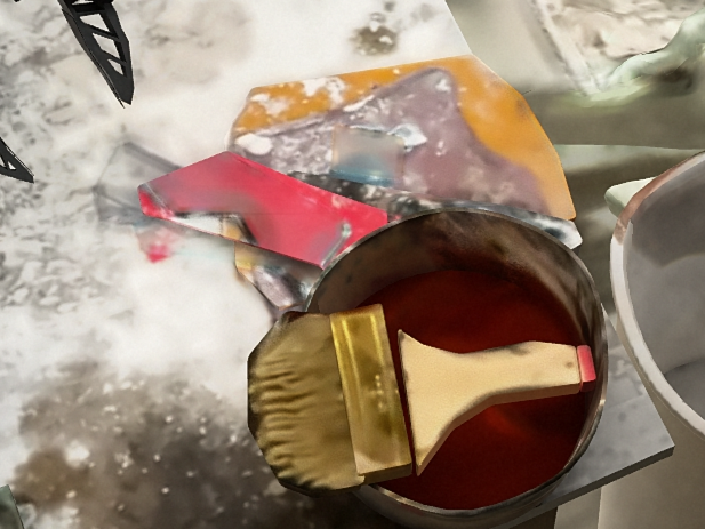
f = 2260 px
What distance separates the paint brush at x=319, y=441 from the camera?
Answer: 1.16 m.
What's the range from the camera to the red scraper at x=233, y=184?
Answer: 1.31 m.
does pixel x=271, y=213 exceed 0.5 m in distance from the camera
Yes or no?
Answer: Yes.
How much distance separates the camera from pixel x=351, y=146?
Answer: 1.33 m.
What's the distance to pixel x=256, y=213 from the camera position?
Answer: 1.30 m.
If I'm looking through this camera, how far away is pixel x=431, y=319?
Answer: 1.26 m.
